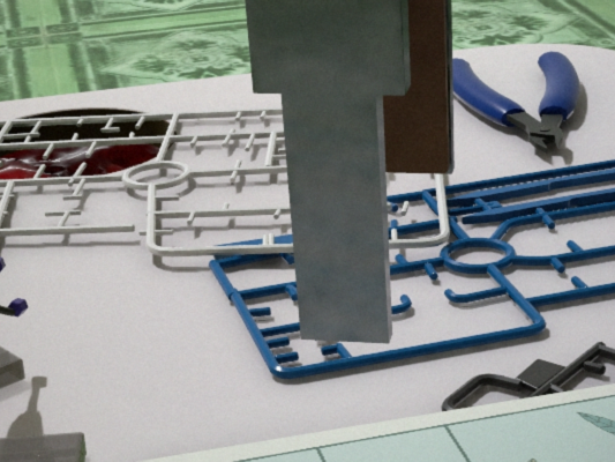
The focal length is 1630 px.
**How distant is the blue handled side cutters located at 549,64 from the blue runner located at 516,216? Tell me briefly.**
They're about 6.1 in apart.

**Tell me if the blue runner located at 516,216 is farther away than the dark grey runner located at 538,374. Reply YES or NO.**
YES

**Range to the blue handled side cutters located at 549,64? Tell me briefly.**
27.7 in.

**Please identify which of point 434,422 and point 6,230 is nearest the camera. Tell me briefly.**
Point 434,422, by the look of it.

